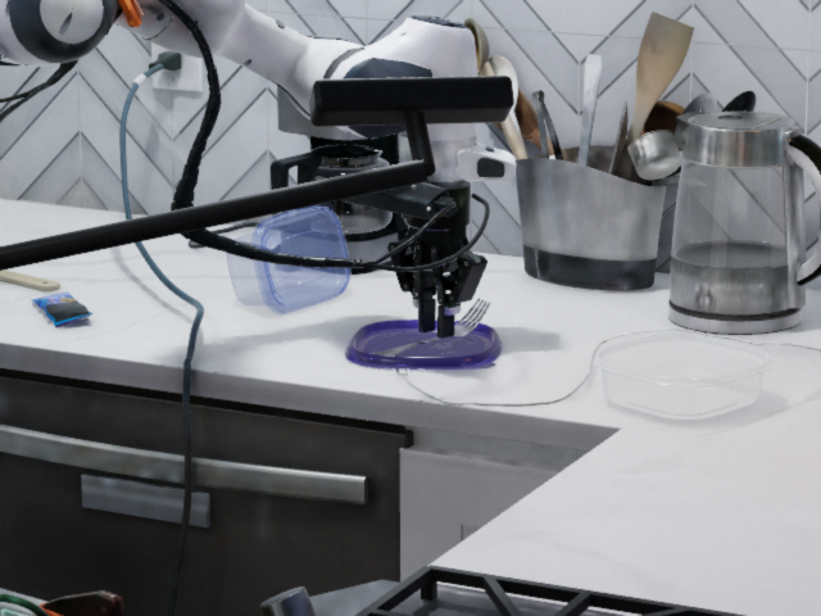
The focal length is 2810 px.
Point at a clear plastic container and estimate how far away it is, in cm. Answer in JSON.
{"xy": [670, 361], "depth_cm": 305.0}
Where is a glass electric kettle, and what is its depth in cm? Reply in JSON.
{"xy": [735, 207], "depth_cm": 320.0}
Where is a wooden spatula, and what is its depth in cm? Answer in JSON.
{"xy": [665, 37], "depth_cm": 336.9}
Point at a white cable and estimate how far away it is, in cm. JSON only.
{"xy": [400, 372], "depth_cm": 306.5}
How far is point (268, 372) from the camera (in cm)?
308.7
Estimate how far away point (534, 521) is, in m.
2.60
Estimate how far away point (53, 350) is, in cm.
318.4
